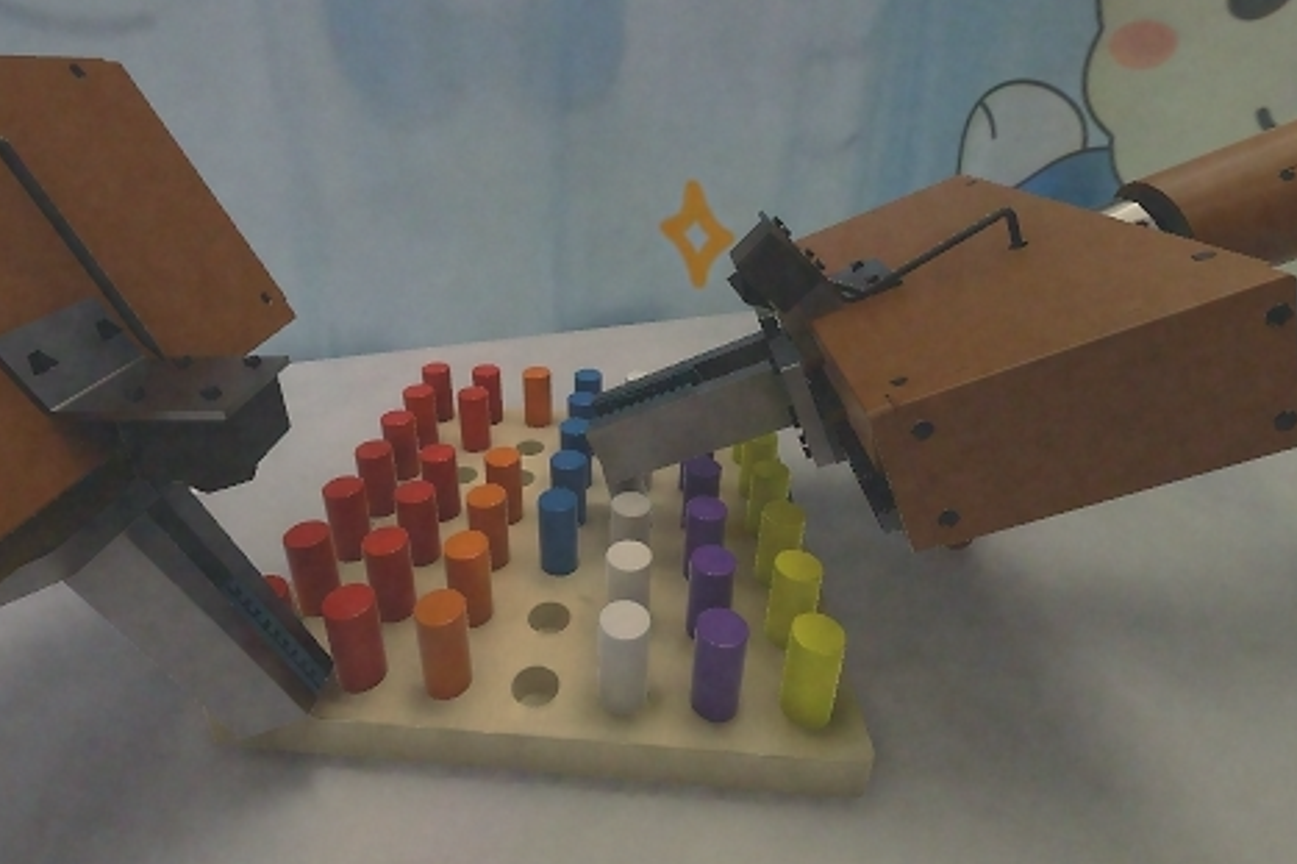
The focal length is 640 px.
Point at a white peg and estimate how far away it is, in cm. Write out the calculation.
Pixel: (626, 654)
Endpoints: (623, 600), (623, 713)
Apparent span = 713 − 600 = 113 px
Actual span ≈ 3.2 cm
Depth = focal length × actual span ÷ apparent span = 640 × 3.2 ÷ 113 = 18.1 cm
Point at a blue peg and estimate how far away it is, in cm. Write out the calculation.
Pixel: (556, 559)
Endpoints: (556, 488), (556, 577)
Apparent span = 577 − 488 = 89 px
Actual span ≈ 3.2 cm
Depth = focal length × actual span ÷ apparent span = 640 × 3.2 ÷ 89 = 23.0 cm
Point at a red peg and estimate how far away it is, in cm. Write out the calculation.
Pixel: (351, 604)
Endpoints: (344, 583), (366, 691)
Apparent span = √((366 − 344)² + (691 − 583)²) = 110 px
Actual span ≈ 3.2 cm
Depth = focal length × actual span ÷ apparent span = 640 × 3.2 ÷ 110 = 18.6 cm
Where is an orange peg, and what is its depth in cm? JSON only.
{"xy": [473, 559], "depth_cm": 19.8}
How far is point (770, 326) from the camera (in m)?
0.232
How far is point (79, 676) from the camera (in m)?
0.208
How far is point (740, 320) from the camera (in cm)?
52.8
